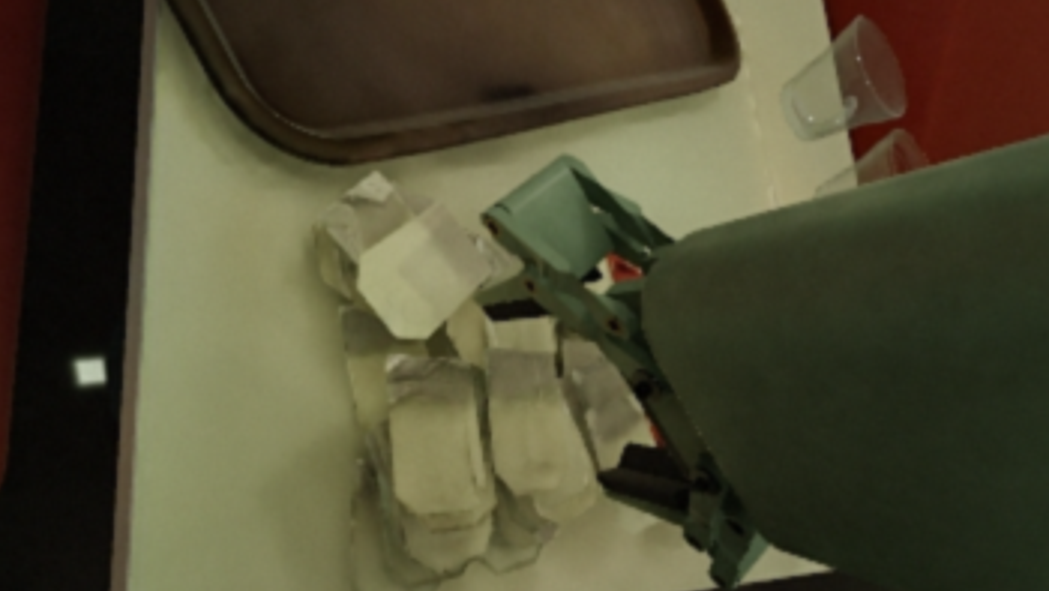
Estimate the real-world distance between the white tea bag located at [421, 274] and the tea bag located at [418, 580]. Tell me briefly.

Roughly 12.2 centimetres.

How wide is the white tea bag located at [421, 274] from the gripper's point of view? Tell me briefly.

Best guess: 3.9 centimetres.

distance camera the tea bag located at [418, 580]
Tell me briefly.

The tea bag located at [418, 580] sits about 27.6 centimetres away.

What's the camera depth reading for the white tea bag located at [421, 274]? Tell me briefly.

Somewhere near 27.8 centimetres.

